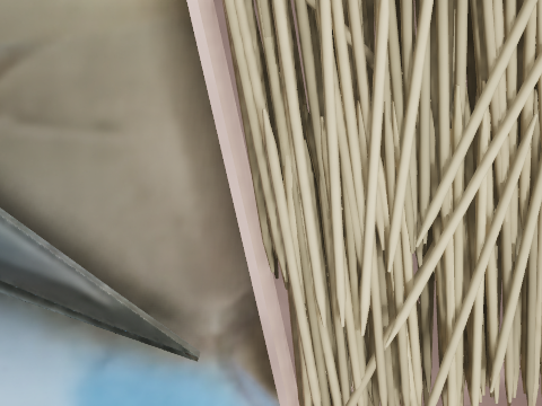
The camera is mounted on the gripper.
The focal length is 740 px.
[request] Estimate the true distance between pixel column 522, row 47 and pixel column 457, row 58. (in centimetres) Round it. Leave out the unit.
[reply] 1
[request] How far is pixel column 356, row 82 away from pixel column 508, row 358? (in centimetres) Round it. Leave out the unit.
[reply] 6
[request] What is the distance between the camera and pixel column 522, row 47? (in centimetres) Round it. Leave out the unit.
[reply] 11
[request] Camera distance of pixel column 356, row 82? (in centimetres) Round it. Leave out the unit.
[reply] 11
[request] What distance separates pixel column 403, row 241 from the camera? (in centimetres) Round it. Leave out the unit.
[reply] 12
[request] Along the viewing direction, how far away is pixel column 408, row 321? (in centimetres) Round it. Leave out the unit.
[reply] 13
